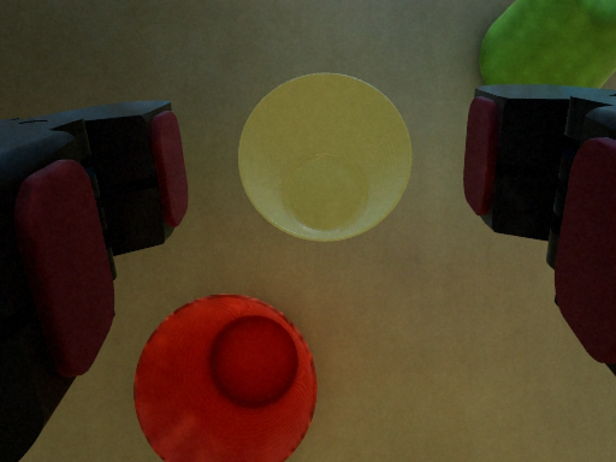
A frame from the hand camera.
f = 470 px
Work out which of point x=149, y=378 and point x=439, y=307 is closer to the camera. Point x=149, y=378.
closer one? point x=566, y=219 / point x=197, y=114 Point x=566, y=219.
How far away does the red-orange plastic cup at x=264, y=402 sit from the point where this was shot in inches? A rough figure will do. 11in.
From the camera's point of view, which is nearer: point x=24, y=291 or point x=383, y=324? Point x=24, y=291.
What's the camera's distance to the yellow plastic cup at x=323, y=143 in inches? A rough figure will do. 11in.
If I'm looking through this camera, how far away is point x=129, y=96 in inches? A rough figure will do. 12in.
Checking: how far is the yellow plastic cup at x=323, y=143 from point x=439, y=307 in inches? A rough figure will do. 5in.
